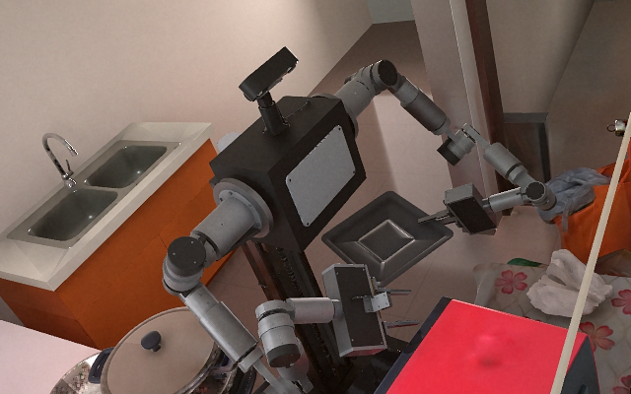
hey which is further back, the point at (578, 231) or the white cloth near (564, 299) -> the point at (578, 231)
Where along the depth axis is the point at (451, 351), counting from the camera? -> 1.2 m
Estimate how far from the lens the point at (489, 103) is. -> 2.7 m
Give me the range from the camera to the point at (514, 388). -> 1.1 m
